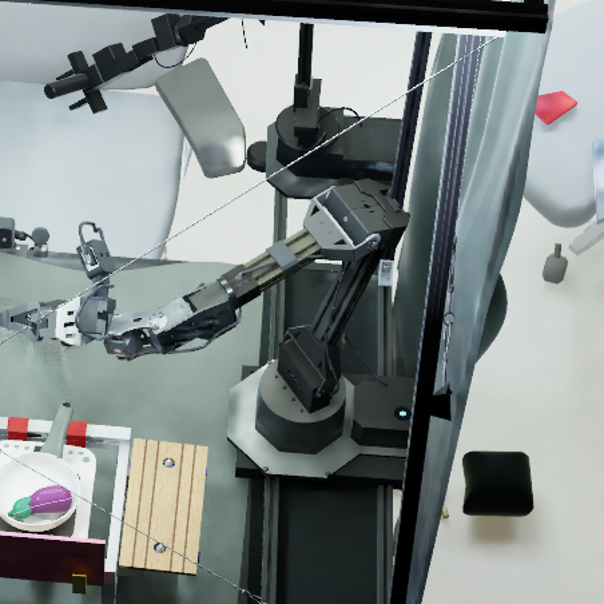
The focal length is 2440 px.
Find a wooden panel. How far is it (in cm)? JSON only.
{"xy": [159, 516], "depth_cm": 330.5}
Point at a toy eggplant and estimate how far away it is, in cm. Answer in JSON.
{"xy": [26, 508], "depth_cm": 324.7}
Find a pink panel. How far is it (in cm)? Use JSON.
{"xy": [32, 556], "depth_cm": 319.9}
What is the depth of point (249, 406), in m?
3.526
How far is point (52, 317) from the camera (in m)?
3.118
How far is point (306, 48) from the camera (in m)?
3.641
